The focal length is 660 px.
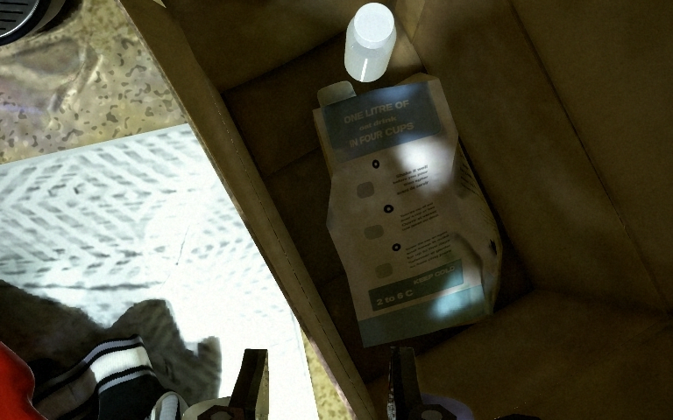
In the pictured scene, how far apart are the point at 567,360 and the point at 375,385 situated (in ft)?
0.59

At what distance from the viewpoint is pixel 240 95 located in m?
0.51

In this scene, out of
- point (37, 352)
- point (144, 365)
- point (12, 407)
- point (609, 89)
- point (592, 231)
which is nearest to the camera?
point (609, 89)

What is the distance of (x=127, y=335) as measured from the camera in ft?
1.66

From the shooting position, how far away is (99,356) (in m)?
0.45

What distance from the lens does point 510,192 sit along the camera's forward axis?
461mm

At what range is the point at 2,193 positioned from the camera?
20.09 inches

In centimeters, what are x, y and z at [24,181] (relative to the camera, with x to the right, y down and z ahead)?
(-24.2, -2.2, 51.1)

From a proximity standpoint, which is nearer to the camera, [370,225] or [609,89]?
[609,89]

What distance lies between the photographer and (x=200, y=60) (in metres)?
0.42

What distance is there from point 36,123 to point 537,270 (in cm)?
40.0

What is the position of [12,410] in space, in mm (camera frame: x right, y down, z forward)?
(-198, 123, 402)

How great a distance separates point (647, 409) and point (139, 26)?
0.833ft

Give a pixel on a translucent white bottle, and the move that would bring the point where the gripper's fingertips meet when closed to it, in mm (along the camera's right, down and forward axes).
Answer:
(356, 57), offset (16, -155, 244)

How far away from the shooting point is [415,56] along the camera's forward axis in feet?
1.67

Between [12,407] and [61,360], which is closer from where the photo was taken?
[12,407]

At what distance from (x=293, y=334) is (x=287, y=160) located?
134 millimetres

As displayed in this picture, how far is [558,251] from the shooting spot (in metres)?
0.42
